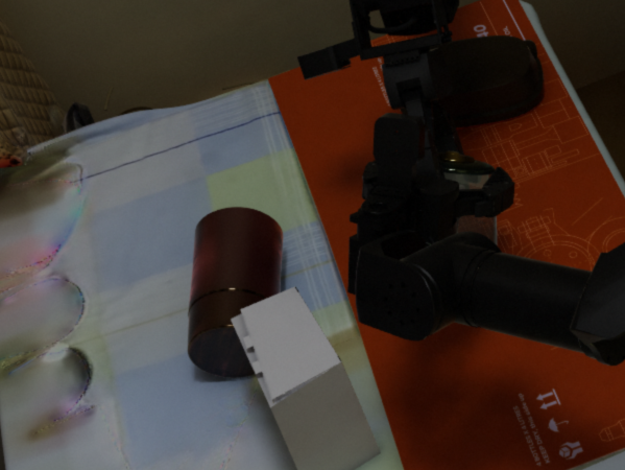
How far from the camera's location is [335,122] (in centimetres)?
216.8

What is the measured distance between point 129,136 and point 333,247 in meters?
0.387

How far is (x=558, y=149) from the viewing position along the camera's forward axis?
2.039 m

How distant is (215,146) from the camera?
2.197m

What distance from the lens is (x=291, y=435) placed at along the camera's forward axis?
1722 mm

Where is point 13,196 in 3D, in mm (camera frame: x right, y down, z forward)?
(-408, -53, 2228)

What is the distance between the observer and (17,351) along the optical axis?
204.6 centimetres

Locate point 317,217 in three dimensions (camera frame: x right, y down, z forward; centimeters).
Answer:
(0.7, -2.2, 206.9)

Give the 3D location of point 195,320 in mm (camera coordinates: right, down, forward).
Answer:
(-135, 98, 1886)

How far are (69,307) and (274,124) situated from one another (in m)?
0.374

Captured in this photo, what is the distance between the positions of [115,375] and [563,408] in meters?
0.554

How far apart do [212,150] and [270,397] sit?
58.7cm

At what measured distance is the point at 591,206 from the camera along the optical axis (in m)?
1.966

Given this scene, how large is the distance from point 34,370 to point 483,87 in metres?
0.668

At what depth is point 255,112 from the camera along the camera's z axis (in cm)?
222.0

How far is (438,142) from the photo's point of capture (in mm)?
1852

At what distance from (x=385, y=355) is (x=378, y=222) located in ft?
1.163

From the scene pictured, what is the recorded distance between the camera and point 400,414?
1843 millimetres
